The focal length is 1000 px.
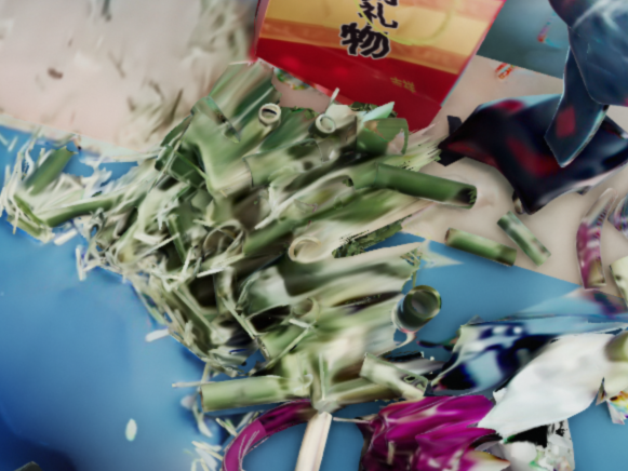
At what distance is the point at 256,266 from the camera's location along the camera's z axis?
0.890 m

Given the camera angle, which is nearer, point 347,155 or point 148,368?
point 148,368

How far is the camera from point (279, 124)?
37.02 inches

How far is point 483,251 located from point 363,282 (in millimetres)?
126

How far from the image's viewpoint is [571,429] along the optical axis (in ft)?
2.984

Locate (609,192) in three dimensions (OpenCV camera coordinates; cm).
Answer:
(29.0, -4.2, 99.7)

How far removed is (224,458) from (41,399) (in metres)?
0.160

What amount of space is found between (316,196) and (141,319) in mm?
191

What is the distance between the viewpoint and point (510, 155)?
96.0 cm

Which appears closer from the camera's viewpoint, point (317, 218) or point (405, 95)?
point (317, 218)

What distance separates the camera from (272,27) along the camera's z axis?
0.957 m

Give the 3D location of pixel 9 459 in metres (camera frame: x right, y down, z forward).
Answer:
(-0.248, 0.182, 0.809)

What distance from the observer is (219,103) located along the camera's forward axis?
0.946 meters

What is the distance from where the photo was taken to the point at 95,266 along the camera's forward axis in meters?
0.885

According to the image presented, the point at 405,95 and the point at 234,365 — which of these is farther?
the point at 405,95

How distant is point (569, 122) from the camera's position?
35.42 inches

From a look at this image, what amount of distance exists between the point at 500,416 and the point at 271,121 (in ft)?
1.091
